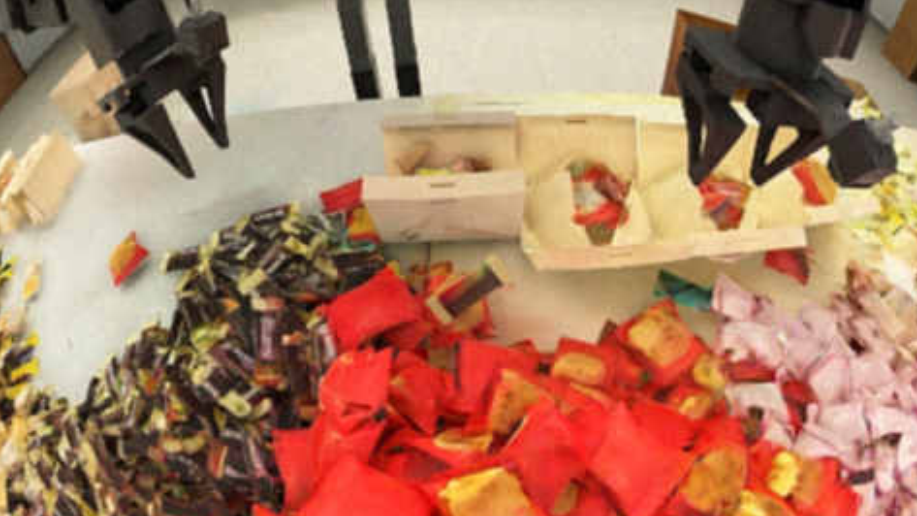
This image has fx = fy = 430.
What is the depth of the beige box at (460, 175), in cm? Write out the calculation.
Actual span ≈ 12.6 cm
Edge pixels: (362, 179), (525, 173)
Apparent span = sqrt((525 - 362)^2 + (179 - 173)^2) = 163 px
Distance = focal length * actual span / apparent span = 430 * 12.6 / 163 = 33.2 cm
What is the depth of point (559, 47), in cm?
200.8
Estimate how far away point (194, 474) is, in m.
0.23
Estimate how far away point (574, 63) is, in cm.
192.0
